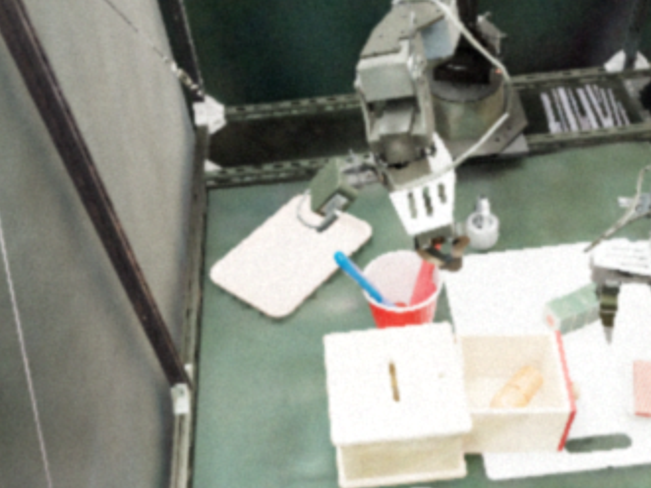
- Tell me if the wooden drawer box located at (382, 404) is farther away than the spot at pixel (199, 298). Answer yes or no.
- no
- Compare the depth of the spot at pixel (209, 205) and the spot at pixel (358, 309); which is closer to the camera?
- the spot at pixel (358, 309)
- Kindly provide the distance between the spot at pixel (358, 309) and the wooden drawer box located at (382, 404). Answer in centimetres.
- 25.9 centimetres
- What's the camera depth reading for the spot at pixel (648, 176) (centimetres)?
- 118.0 centimetres
- Where along the depth axis is the spot at pixel (640, 54), counting from the camera (centimetres)?
- 135.1 centimetres
- Estimate the camera's range to the spot at pixel (514, 361). Answer in centimetres.
- 89.5 centimetres
- Can you tell how far the spot at pixel (122, 272) is from the camera (centimetres)?
- 77.6 centimetres
